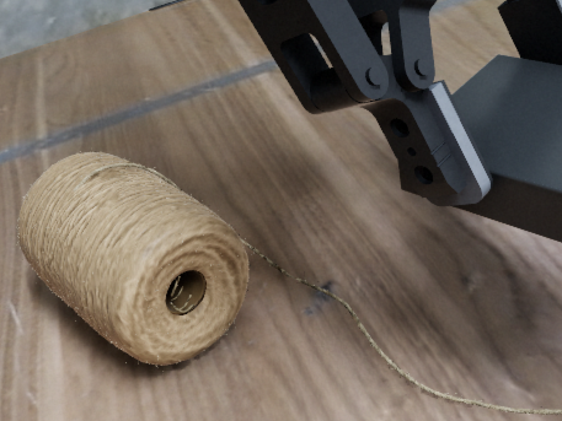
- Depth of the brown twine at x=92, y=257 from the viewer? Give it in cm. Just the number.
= 32.4
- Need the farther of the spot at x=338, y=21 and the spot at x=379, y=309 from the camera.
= spot at x=379, y=309
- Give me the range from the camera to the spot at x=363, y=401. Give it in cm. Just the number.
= 31.3
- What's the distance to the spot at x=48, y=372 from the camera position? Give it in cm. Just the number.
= 36.6
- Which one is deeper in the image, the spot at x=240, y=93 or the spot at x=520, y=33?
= spot at x=240, y=93
